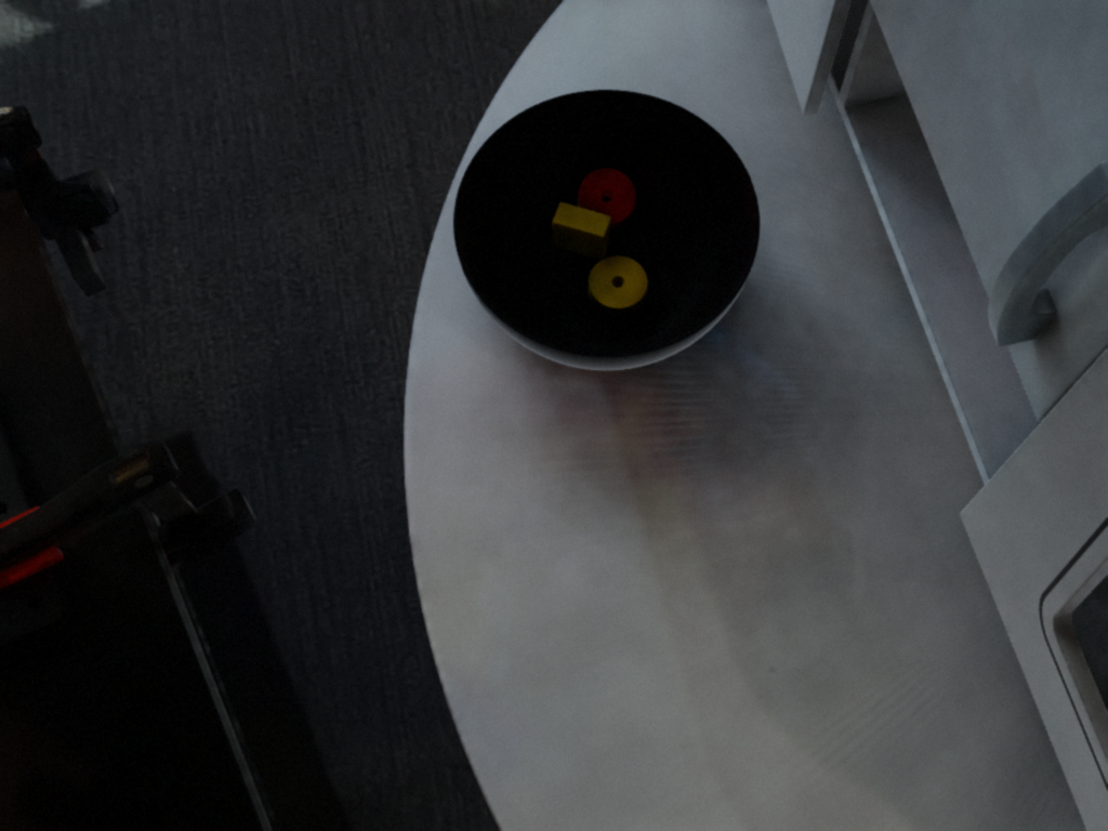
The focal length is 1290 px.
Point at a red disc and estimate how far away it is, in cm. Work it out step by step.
Position in the image: (602, 184)
Edges: (584, 178), (632, 212)
Apparent span = √((632 − 584)² + (212 − 178)²) = 59 px
Physical span ≈ 3.6 cm
Depth = focal length × physical span ÷ apparent span = 1290 × 3.6 ÷ 59 = 78.7 cm
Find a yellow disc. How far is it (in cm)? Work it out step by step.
Position in the image: (625, 299)
Edges: (617, 256), (617, 317)
Apparent span = 317 − 256 = 61 px
Physical span ≈ 3.7 cm
Depth = focal length × physical span ÷ apparent span = 1290 × 3.7 ÷ 61 = 78.2 cm
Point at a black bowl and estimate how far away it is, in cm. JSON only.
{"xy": [668, 232], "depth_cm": 78.9}
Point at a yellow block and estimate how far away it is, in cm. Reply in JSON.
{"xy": [571, 233], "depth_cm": 76.4}
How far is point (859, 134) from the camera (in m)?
0.728
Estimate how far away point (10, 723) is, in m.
0.590
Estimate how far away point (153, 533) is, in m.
0.634
